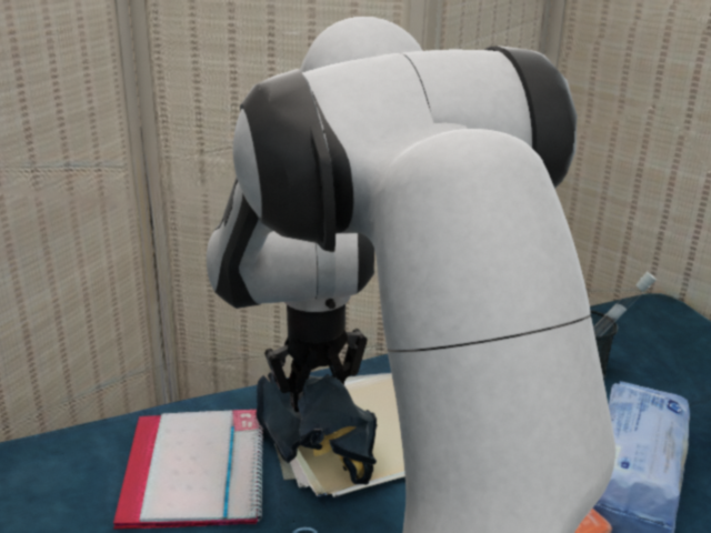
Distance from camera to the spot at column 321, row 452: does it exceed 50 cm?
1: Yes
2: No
1
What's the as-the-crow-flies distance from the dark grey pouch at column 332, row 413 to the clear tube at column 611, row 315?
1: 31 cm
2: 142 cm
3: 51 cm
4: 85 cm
3
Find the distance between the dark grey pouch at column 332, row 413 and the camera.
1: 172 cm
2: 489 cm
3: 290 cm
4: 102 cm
4
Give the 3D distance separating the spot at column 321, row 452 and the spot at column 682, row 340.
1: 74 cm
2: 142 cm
1
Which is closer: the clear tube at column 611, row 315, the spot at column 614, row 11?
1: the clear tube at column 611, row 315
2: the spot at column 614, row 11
1
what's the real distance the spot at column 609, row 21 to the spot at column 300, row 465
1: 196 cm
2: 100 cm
2
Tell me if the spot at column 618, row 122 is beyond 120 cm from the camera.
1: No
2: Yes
2
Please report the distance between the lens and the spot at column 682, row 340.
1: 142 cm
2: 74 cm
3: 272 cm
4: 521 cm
1
